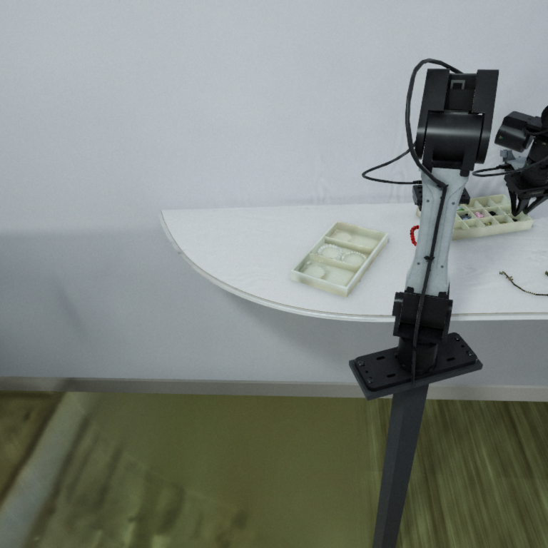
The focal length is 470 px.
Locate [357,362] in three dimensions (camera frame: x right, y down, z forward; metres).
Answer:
(0.144, 0.152, 0.801)

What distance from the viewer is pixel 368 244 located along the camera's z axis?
111.0 cm

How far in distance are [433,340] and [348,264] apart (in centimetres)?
32.7

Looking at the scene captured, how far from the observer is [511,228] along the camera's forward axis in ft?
3.632

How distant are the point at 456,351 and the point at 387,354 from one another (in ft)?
0.384

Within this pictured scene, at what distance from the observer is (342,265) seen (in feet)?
3.398

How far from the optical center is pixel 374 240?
111.9 centimetres

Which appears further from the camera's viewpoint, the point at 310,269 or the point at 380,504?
the point at 380,504

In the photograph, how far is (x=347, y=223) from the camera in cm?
114.7

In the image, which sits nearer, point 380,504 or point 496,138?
point 496,138

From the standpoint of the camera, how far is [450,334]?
2.753 feet

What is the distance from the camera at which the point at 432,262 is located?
689 mm

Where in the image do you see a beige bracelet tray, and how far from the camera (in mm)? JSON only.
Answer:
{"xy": [352, 240], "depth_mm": 1126}

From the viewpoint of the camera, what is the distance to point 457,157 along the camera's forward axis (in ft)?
2.036

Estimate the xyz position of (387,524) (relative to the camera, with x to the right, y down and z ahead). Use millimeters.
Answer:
(275, 604, 1130)

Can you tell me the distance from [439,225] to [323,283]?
357 mm

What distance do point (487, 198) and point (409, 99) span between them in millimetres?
735

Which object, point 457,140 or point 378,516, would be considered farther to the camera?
point 378,516
